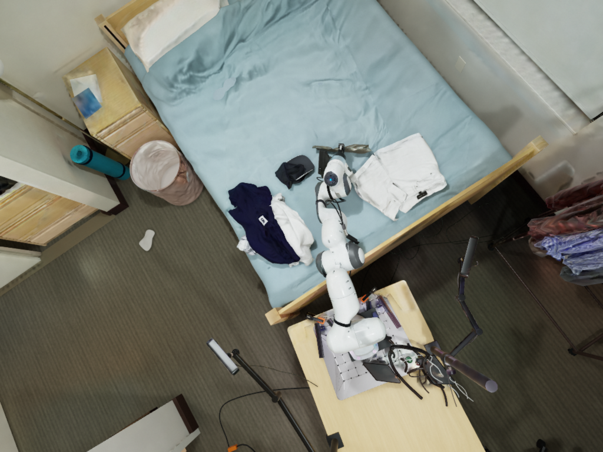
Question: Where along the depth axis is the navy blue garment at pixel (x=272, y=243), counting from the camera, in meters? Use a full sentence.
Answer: The navy blue garment at pixel (x=272, y=243) lies at roughly 1.93 m from the camera.

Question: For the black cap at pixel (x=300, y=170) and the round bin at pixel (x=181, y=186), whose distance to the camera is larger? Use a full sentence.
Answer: Depth comparison of the black cap at pixel (x=300, y=170) and the round bin at pixel (x=181, y=186): the farther is the round bin.

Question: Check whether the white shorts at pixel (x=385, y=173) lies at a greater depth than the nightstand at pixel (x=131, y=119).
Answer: no

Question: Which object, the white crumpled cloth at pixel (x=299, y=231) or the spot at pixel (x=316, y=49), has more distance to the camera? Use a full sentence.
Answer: Between the white crumpled cloth at pixel (x=299, y=231) and the spot at pixel (x=316, y=49), the greater distance from the camera belongs to the spot at pixel (x=316, y=49).

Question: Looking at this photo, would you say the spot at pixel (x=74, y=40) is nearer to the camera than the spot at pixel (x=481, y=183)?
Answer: no

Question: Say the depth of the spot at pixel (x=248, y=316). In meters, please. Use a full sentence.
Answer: The estimated depth of the spot at pixel (x=248, y=316) from the camera is 2.79 m.

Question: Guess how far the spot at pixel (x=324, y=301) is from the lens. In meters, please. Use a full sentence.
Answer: From the lens, the spot at pixel (x=324, y=301) is about 2.74 m away.

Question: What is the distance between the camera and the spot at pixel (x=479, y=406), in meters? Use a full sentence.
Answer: The distance from the camera to the spot at pixel (x=479, y=406) is 2.49 m.

